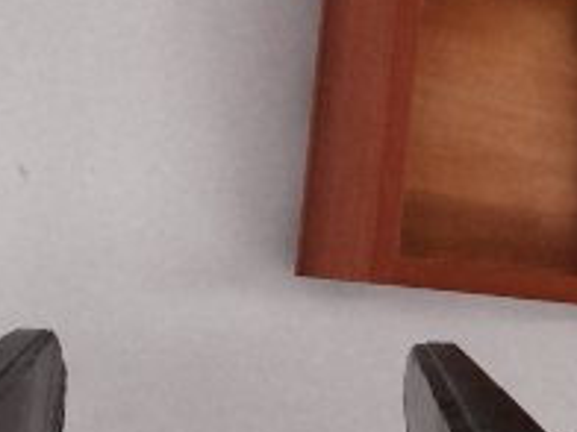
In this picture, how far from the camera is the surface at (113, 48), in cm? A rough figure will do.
About 29cm from the camera.
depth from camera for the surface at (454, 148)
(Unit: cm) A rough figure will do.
About 31cm.
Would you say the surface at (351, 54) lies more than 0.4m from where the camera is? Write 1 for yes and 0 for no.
0
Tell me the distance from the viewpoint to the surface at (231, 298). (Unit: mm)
Close to 302mm.
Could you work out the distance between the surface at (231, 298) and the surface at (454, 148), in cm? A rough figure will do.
roughly 7cm
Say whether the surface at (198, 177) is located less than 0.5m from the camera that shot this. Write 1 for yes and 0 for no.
1
